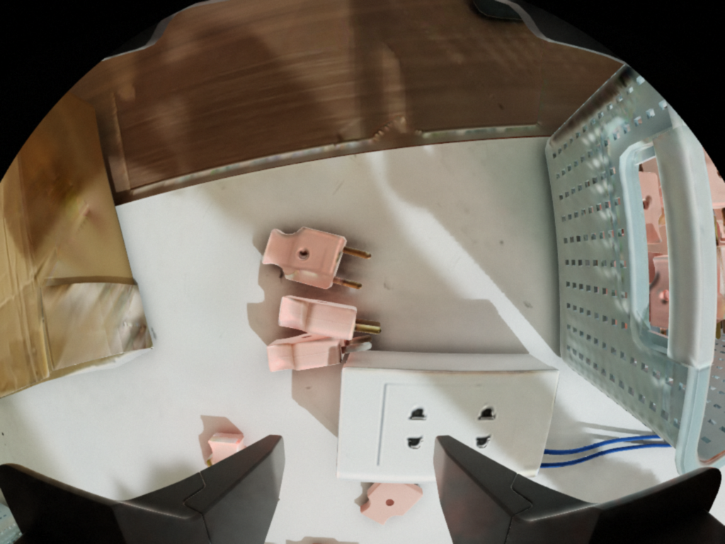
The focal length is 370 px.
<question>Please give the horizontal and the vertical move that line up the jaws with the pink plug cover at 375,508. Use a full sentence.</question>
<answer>Aiming the tool tip at the pink plug cover without moving forward requires 1.0 cm right and 11.7 cm down.</answer>
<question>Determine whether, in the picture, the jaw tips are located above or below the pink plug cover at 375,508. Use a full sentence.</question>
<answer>The jaw tips appear above the pink plug cover at 375,508 in the picture.</answer>
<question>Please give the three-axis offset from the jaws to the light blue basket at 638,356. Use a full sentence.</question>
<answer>Expressed in the hand's own frame, the displacement to the light blue basket at 638,356 is 12.0 cm right, 1.6 cm up and 2.5 cm forward.</answer>
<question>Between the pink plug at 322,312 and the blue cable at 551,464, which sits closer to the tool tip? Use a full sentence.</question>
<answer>Measured against the pink plug at 322,312 and the blue cable at 551,464, the gripper tips sit closer to the pink plug.</answer>
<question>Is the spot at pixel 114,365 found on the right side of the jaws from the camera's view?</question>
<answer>No</answer>
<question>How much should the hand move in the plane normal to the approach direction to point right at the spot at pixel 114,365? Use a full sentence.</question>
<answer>The sideways and vertical offset from the gripper's axis to the spot at pixel 114,365 is 18.7 cm left and 2.5 cm down.</answer>
